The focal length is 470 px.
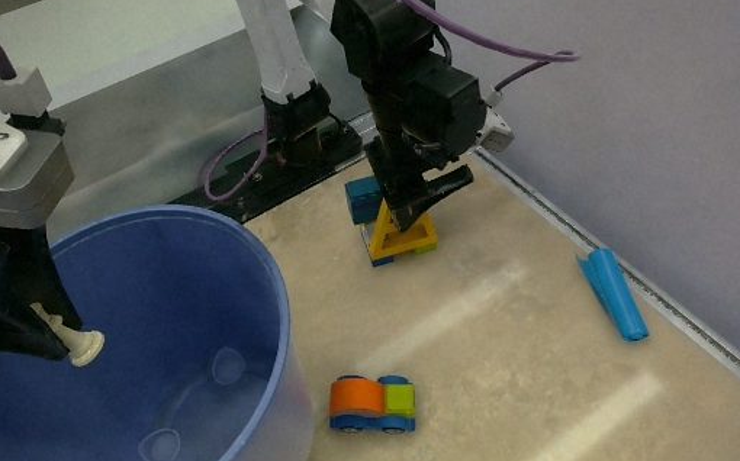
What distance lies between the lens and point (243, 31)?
3.437 ft

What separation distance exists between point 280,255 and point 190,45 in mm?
626

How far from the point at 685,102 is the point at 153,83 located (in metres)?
0.917

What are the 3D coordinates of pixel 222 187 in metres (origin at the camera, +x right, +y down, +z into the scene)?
(-0.246, -0.071, 0.767)

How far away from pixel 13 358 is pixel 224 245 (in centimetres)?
18.8

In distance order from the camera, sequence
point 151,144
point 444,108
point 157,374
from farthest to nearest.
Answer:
point 151,144 > point 157,374 > point 444,108

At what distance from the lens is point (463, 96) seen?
1.322ft

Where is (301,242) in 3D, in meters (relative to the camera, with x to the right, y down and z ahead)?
(-0.105, 0.018, 0.699)

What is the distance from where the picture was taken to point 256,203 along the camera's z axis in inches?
29.36

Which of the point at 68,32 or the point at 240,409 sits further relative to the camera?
the point at 68,32

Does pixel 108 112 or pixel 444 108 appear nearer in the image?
pixel 444 108

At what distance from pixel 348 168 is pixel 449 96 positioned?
0.405 meters

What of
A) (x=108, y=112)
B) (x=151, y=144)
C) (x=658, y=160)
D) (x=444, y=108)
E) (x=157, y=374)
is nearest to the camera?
(x=444, y=108)

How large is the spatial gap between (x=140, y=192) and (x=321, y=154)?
0.316m

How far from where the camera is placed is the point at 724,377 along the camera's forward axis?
55.3cm

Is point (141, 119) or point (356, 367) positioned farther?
point (141, 119)

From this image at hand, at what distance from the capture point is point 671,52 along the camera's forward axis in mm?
500

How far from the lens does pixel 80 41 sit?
115.0 centimetres

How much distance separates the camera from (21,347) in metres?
0.291

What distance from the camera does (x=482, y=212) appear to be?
713 millimetres

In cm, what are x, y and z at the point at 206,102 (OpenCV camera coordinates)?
(-32.2, -25.3, 90.4)

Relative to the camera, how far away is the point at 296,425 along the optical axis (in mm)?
405

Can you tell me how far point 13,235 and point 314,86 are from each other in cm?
45.5
